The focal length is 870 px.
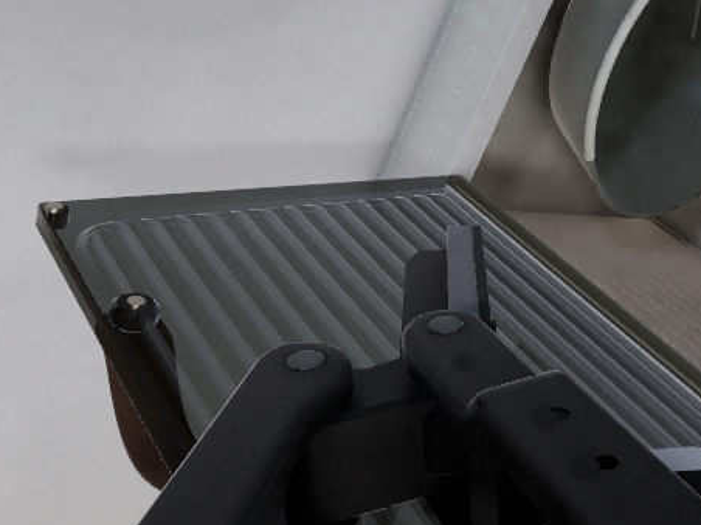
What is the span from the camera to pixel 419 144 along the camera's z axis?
0.44 meters

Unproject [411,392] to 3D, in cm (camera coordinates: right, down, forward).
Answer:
(0.8, 1.7, 11.7)

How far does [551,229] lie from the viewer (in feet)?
1.72

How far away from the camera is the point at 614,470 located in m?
0.08

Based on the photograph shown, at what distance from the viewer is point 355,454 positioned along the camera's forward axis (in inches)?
4.57

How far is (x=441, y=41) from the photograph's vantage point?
1.392 ft

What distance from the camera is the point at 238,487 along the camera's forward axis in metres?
0.09

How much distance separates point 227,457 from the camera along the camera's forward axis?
0.325ft

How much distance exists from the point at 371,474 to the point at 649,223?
544 millimetres

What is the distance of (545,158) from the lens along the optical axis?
0.52m

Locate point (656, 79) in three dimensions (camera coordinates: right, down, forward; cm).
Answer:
(18.8, -11.2, 50.5)

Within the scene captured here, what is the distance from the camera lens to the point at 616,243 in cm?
54.6

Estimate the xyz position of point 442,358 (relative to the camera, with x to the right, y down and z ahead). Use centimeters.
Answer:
(1.2, 1.2, 11.1)
